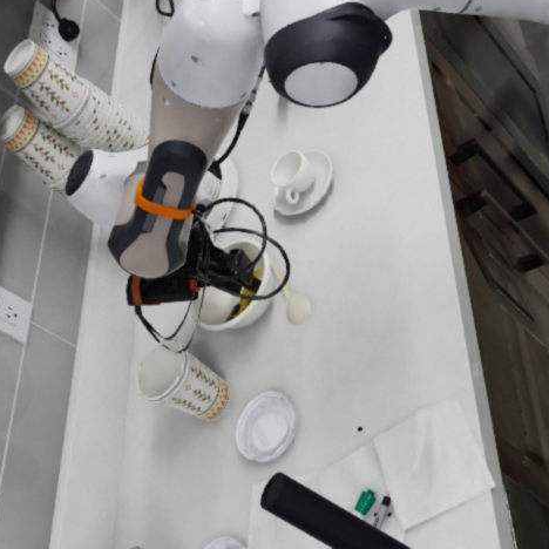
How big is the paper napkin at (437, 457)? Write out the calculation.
Real size ≈ 11.7 cm
Edges: (386, 481), (475, 441)
Size in pixels = √((475 − 386)² + (481 − 441)²) = 98 px
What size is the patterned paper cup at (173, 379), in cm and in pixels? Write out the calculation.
Real size ≈ 13.9 cm
Edges: (145, 355), (217, 418)
Size in pixels = √((217 − 145)² + (418 − 355)²) = 96 px
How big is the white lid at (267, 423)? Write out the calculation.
Real size ≈ 9.6 cm
Edges: (250, 459), (282, 395)
Size in pixels = √((282 − 250)² + (459 − 395)²) = 72 px
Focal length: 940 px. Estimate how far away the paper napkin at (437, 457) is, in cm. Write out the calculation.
Depth = focal length × real size ÷ size in pixels = 940 × 11.7 ÷ 98 = 112.2 cm
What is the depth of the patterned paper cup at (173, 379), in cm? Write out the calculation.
Depth = focal length × real size ÷ size in pixels = 940 × 13.9 ÷ 96 = 136.1 cm
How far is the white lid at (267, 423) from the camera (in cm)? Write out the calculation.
Depth = focal length × real size ÷ size in pixels = 940 × 9.6 ÷ 72 = 125.3 cm
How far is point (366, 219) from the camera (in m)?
1.374
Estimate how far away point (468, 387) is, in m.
1.118
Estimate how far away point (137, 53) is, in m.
1.984
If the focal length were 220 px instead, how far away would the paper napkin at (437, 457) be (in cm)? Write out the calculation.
Depth = focal length × real size ÷ size in pixels = 220 × 11.7 ÷ 98 = 26.3 cm
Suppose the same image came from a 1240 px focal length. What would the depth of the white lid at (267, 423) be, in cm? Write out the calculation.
Depth = focal length × real size ÷ size in pixels = 1240 × 9.6 ÷ 72 = 165.3 cm
